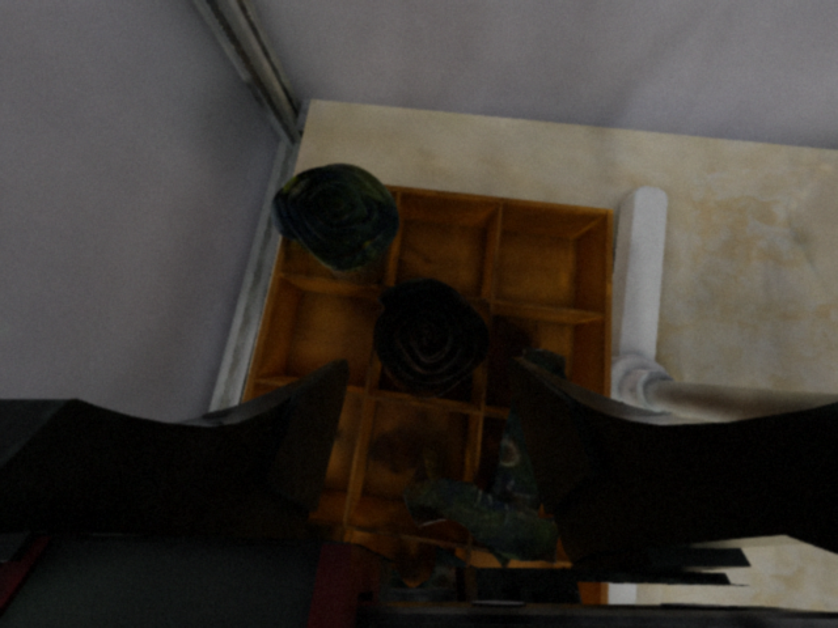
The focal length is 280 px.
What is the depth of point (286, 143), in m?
0.34
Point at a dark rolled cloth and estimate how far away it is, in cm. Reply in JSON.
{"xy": [406, 331], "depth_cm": 18.7}
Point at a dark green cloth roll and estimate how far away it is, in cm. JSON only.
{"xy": [314, 203], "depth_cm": 20.0}
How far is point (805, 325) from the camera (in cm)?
25.2
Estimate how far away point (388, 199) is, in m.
0.20
